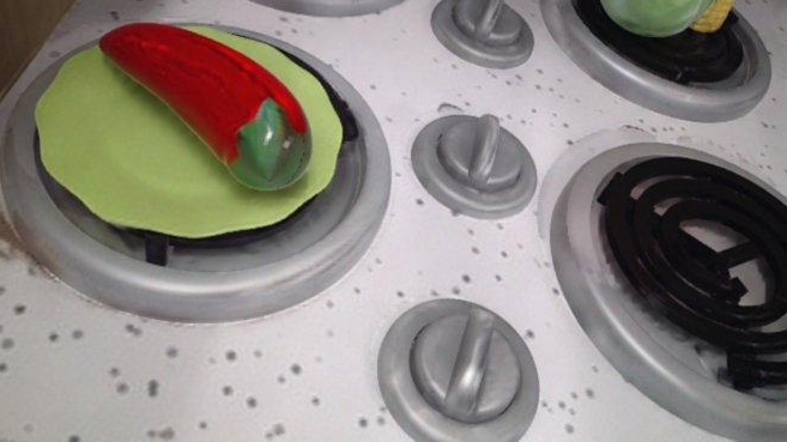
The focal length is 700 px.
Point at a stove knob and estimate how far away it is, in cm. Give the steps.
Position in the image: (478, 141)
Edge pixels: (456, 122), (503, 190)
Span in the image = √((503 - 456)² + (190 - 122)²) = 83 px
Physical span ≈ 3.5 cm
Distance = focal length · physical span / span in the image = 700 · 3.5 / 83 = 29.5 cm
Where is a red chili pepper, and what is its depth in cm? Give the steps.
Position in the image: (204, 73)
Edge pixels: (183, 122), (242, 59)
Span in the image = √((242 - 183)² + (122 - 59)²) = 86 px
Physical span ≈ 2.8 cm
Distance = focal length · physical span / span in the image = 700 · 2.8 / 86 = 22.8 cm
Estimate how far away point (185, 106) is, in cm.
22.2
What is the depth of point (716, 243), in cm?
29.9
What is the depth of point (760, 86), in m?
0.374
